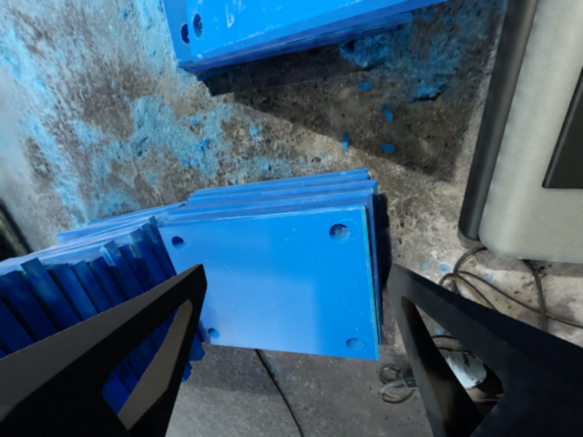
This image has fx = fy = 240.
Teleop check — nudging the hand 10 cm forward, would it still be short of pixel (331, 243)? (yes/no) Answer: Yes
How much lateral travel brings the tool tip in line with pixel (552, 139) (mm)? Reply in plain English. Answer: The left/right gap between the gripper fingers and pixel (552, 139) measures 362 mm right.
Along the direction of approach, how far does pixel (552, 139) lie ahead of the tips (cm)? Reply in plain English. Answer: Along where the gripper points, the separation between its tips and pixel (552, 139) is 25.6 cm.
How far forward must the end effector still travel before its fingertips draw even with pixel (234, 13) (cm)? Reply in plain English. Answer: Depth-wise, along the approach, pixel (234, 13) lies in front of the fingers by 38.6 cm.
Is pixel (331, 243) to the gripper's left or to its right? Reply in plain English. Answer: Horizontally, pixel (331, 243) is offset from the gripper to the right.
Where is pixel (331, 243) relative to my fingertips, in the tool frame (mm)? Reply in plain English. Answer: The hand-frame displacement from the fingertips to pixel (331, 243) is 76 mm right, 193 mm down and 304 mm forward.
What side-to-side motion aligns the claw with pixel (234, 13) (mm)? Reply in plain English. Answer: To be in line with pixel (234, 13), the fingertips should slide 91 mm left.
